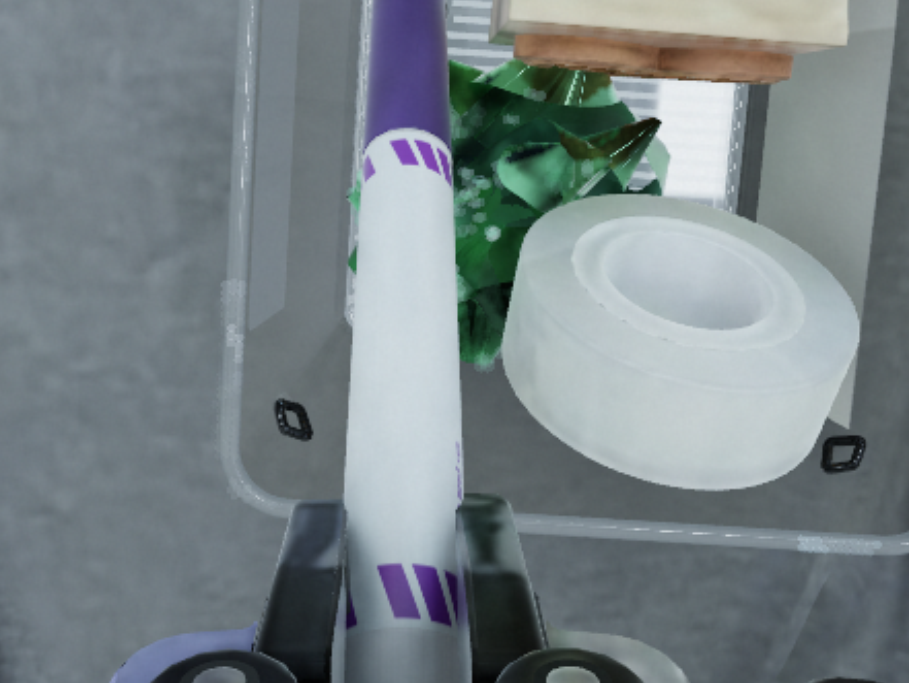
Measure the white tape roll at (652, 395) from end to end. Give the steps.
Real size ≈ 4.9 cm
Endpoints: (513, 288), (835, 396)
Apparent size = √((835 - 513)² + (396 - 288)²) = 340 px
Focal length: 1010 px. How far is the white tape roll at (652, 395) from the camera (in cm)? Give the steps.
Distance from the camera = focal length · real size / apparent size = 1010 · 4.9 / 340 = 14.6 cm
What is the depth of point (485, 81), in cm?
18.5
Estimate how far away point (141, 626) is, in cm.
22.0
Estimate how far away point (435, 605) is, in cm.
10.3
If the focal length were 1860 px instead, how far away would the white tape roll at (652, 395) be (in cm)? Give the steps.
Distance from the camera = focal length · real size / apparent size = 1860 · 4.9 / 340 = 26.8 cm
